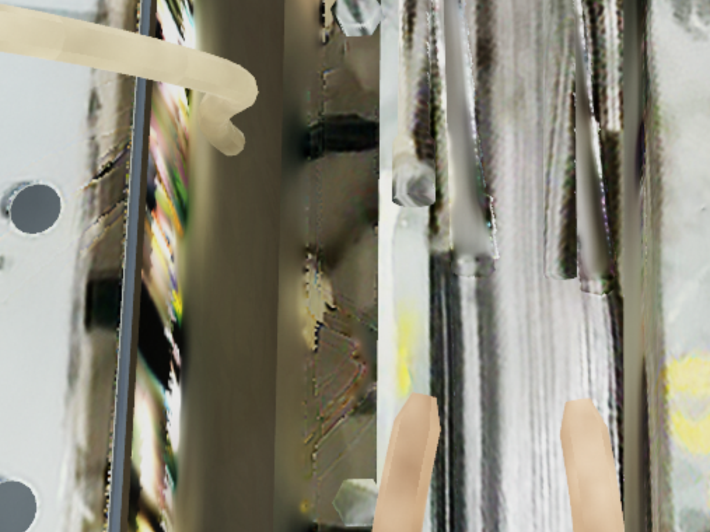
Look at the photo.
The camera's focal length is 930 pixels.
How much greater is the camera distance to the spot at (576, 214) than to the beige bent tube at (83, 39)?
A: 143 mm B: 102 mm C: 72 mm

B

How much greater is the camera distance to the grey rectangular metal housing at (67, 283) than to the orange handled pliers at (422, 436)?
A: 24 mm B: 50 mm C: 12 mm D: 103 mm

B

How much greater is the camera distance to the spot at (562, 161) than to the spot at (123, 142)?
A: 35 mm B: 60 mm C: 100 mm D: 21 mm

B

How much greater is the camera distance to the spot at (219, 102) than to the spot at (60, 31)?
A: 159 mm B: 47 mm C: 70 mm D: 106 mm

C

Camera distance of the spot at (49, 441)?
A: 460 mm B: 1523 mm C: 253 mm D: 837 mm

C

